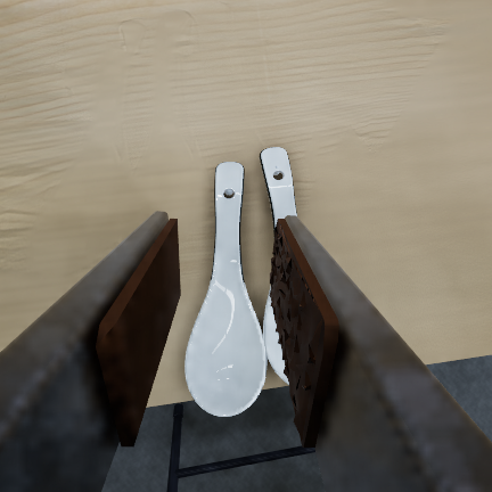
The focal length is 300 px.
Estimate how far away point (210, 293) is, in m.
0.164
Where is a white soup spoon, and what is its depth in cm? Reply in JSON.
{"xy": [234, 383], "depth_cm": 16.5}
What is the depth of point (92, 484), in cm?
3.9
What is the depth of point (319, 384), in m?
0.043
